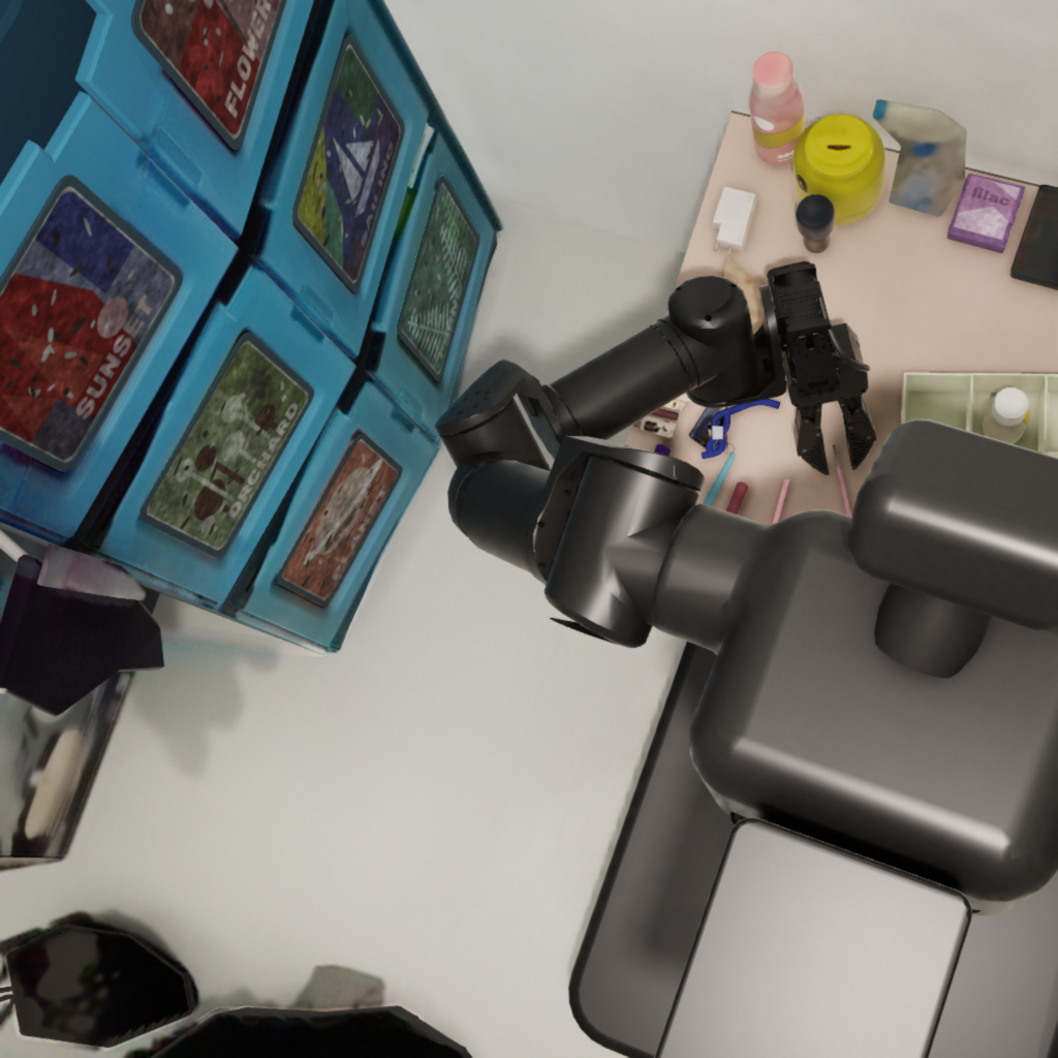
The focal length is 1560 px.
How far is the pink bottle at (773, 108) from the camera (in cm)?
173.7
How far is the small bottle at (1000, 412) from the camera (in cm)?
159.5
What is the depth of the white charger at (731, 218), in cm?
180.2
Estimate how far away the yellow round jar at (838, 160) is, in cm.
184.1
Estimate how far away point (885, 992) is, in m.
0.92
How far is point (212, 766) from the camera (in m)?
2.44
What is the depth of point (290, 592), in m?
2.18
